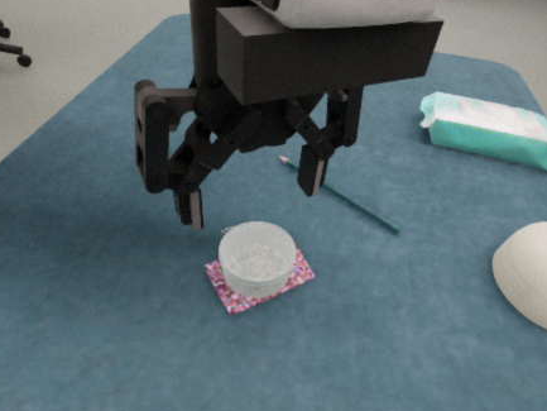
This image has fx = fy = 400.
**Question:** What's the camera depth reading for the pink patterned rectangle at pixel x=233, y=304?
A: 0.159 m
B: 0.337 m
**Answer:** B

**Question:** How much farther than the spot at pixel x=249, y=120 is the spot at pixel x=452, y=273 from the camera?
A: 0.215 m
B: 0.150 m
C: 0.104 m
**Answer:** B

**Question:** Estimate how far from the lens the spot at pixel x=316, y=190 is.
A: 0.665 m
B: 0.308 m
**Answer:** B

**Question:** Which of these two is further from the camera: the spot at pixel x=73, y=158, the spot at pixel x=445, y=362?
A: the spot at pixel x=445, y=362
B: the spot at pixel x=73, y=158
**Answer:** B

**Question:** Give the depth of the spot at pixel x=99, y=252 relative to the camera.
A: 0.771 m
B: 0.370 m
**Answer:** B

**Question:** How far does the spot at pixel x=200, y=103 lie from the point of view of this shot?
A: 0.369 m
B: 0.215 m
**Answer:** B

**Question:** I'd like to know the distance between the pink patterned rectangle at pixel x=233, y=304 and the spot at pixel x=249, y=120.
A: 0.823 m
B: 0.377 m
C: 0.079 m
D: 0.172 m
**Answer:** D

